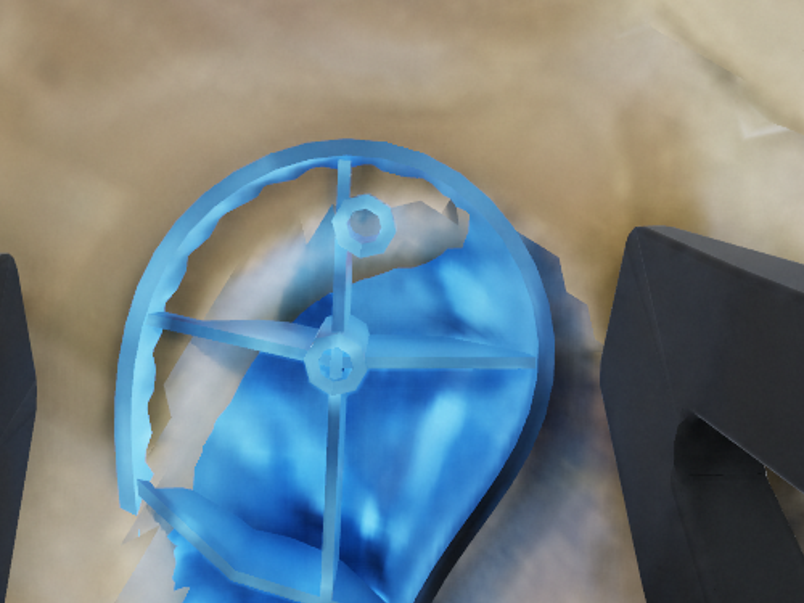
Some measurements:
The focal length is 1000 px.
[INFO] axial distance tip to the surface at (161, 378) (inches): 0.3
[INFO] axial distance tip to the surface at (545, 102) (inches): 0.7
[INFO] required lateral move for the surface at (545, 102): right
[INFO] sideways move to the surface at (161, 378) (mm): 14 left
